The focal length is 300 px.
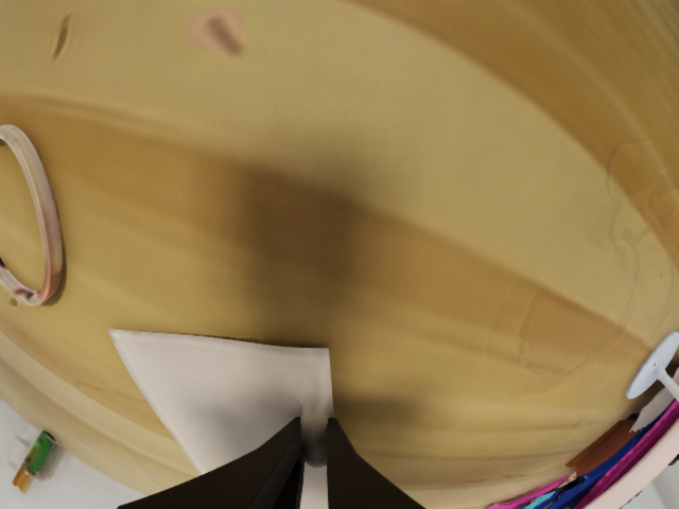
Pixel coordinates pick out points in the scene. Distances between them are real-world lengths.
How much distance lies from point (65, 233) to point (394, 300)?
120mm

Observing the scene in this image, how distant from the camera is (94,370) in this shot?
105 mm

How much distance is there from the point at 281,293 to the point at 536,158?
0.277ft

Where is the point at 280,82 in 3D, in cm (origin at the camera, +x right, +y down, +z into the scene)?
(-1.4, -4.1, 6.1)

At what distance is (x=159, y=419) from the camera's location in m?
0.117

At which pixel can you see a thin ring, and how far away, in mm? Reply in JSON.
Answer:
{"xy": [22, 153], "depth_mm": 55}

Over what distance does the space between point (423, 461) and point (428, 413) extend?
5.2 centimetres

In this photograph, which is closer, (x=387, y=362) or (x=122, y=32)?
(x=122, y=32)

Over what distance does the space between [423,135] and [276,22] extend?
0.152 ft

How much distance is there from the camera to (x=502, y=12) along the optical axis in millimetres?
51

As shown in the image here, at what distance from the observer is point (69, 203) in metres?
0.071

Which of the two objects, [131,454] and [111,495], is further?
[111,495]

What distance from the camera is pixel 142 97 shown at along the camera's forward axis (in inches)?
2.37

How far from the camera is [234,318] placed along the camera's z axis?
8.8 centimetres

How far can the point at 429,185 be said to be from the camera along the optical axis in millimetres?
72

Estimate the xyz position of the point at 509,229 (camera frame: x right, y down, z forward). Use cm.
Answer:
(5.0, -0.7, 7.7)

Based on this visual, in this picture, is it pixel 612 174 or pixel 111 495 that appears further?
pixel 111 495

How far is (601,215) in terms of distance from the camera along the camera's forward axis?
7.5 cm
